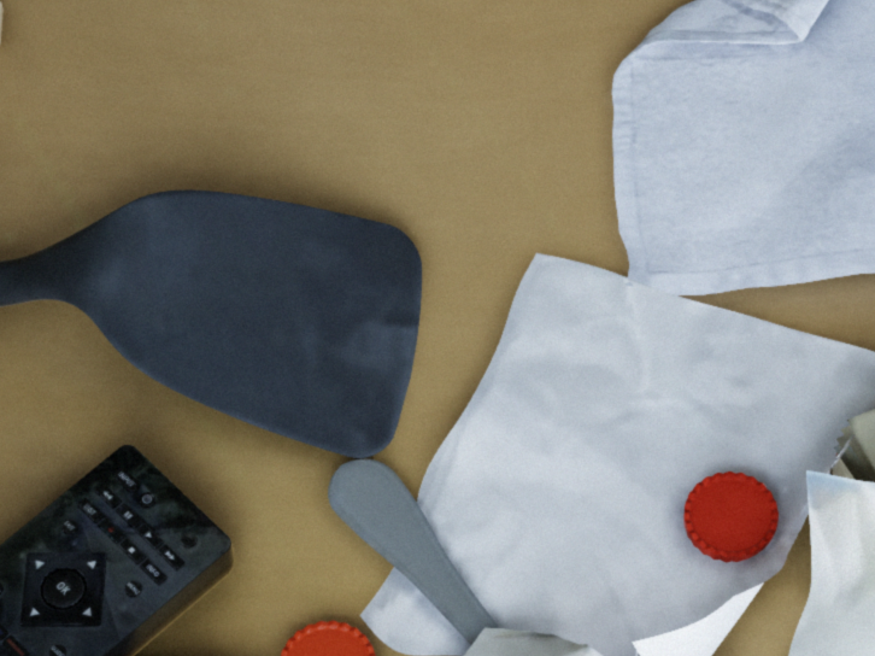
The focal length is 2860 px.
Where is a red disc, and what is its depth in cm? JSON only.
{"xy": [729, 515], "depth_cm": 96.0}
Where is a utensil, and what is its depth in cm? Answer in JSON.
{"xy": [359, 492], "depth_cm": 96.3}
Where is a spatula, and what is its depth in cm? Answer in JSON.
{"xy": [286, 294], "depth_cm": 98.8}
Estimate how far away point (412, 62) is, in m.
1.062
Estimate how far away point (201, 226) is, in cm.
98.6
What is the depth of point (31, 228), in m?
1.020
